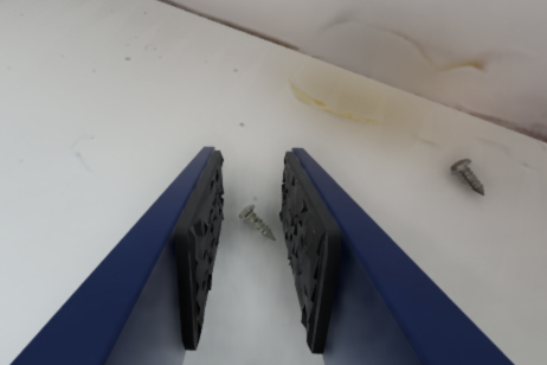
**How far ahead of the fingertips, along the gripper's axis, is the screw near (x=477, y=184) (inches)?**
0.3 in

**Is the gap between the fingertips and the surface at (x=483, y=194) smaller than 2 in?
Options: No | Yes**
No

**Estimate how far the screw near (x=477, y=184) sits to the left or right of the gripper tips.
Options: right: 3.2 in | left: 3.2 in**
right: 3.2 in

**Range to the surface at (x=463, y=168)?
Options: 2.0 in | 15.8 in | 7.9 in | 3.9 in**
3.9 in

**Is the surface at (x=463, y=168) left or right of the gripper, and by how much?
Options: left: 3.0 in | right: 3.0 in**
right: 3.0 in

